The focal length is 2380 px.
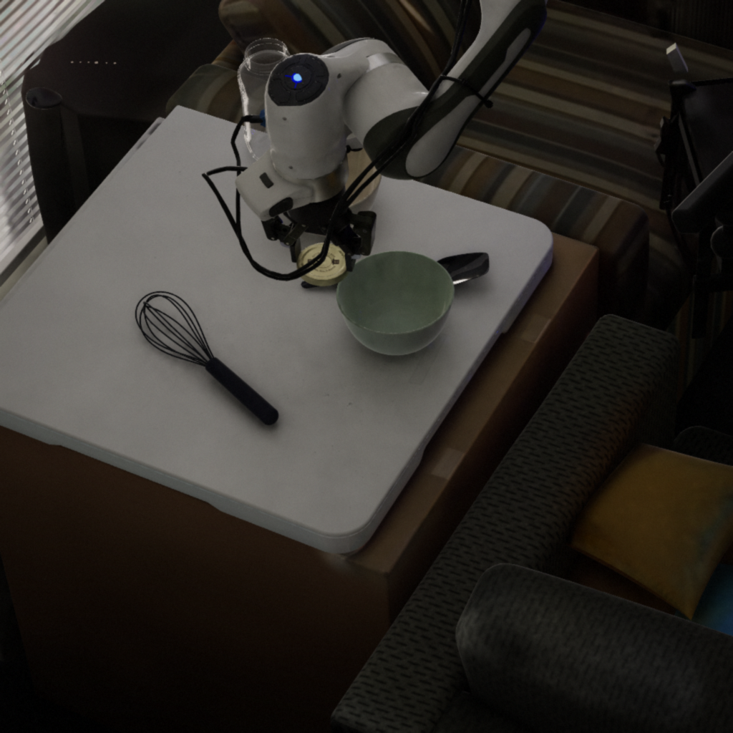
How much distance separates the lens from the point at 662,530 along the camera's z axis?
288.2 cm

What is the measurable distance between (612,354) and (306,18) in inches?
29.04

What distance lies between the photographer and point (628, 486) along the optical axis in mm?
2961

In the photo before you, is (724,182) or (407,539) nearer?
(724,182)

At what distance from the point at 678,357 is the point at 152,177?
76.6cm

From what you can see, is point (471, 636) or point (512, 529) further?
point (512, 529)

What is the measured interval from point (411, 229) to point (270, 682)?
2.076 feet

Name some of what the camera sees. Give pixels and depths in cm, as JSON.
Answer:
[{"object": "yellow pillow", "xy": [665, 535], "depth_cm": 287.6}, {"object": "black whisk", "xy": [221, 371], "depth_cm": 299.2}, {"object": "green bowl", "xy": [390, 314], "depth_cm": 307.9}]

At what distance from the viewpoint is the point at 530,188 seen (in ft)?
10.868

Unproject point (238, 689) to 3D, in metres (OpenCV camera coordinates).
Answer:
(-0.174, 0.437, 3.217)

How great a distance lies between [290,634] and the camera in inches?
120.10

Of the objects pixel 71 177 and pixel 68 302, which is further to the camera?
pixel 71 177

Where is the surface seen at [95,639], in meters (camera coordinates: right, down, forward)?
(-0.378, 0.381, 3.318)

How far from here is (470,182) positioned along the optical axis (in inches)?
130.90

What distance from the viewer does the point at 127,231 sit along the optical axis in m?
3.217

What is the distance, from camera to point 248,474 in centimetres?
291.0

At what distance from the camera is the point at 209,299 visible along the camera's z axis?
3120 millimetres

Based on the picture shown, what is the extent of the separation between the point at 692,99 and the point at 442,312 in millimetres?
501
